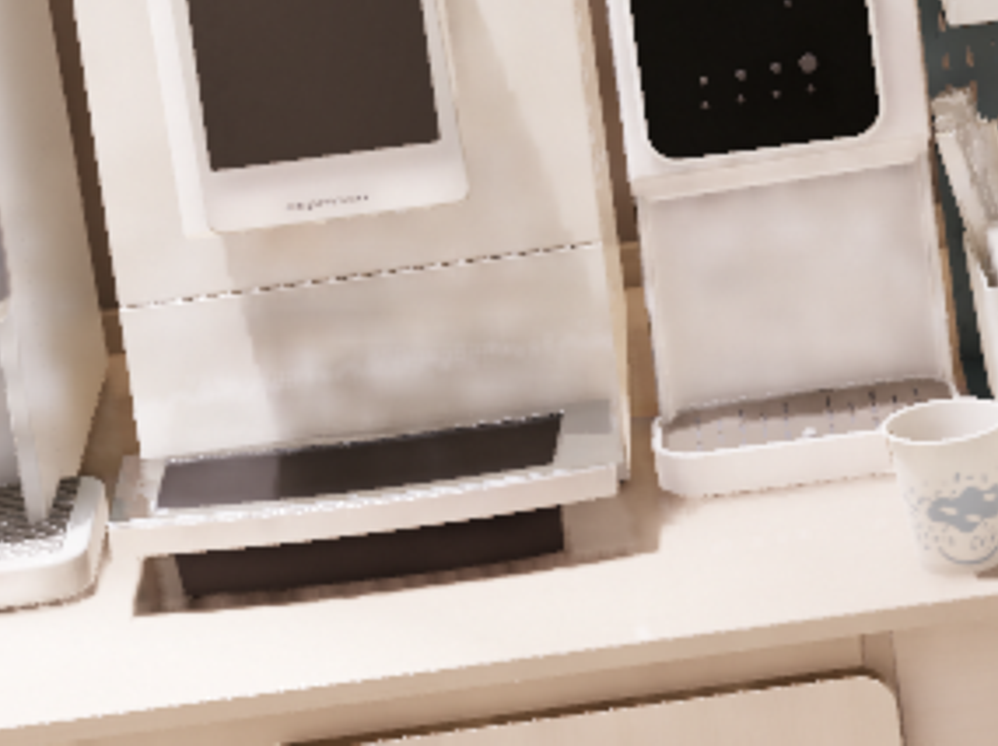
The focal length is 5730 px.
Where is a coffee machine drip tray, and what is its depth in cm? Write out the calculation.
Pixel: (197, 513)
Edge pixels: (109, 535), (615, 474)
Span in pixels = √((615 − 109)² + (535 − 474)²) = 510 px
Physical span ≈ 30.1 cm
Distance = focal length × physical span ÷ span in pixels = 5730 × 30.1 ÷ 510 = 338.2 cm
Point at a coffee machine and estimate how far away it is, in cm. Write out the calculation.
Pixel: (302, 141)
Edge pixels: (98, 158), (597, 96)
Span in pixels = √((597 − 98)² + (158 − 96)²) = 503 px
Physical span ≈ 30.1 cm
Distance = focal length × physical span ÷ span in pixels = 5730 × 30.1 ÷ 503 = 342.9 cm
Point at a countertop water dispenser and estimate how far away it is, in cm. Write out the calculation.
Pixel: (835, 246)
Edge pixels: (623, 129), (923, 89)
Span in pixels = √((923 − 623)² + (129 − 89)²) = 303 px
Physical span ≈ 18.4 cm
Distance = focal length × physical span ÷ span in pixels = 5730 × 18.4 ÷ 303 = 348.0 cm
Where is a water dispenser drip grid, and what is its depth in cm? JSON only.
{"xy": [814, 415], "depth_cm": 355.4}
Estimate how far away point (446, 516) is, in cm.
339.7
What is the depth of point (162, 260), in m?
3.475
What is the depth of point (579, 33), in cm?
351.4
